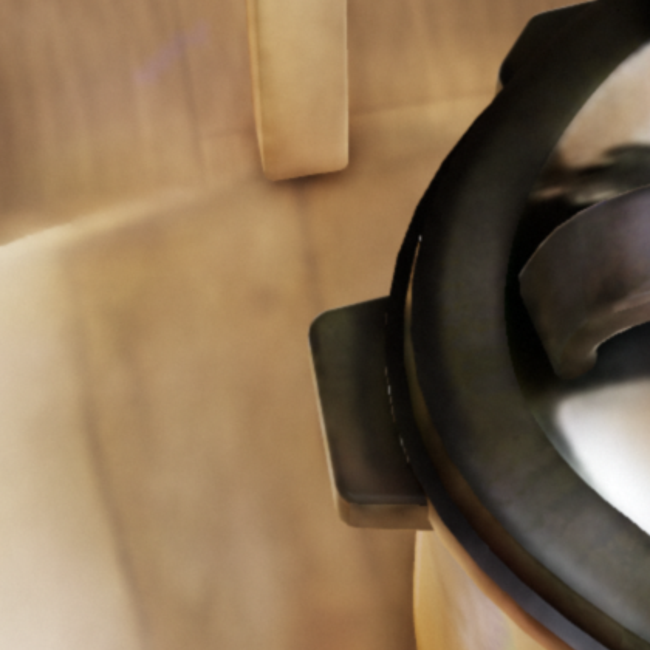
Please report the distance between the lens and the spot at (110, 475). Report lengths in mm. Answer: The camera is 1105 millimetres from the spot at (110, 475).
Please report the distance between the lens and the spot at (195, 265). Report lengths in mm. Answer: The camera is 1150 millimetres from the spot at (195, 265).
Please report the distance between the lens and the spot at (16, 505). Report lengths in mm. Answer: The camera is 1100 millimetres from the spot at (16, 505).
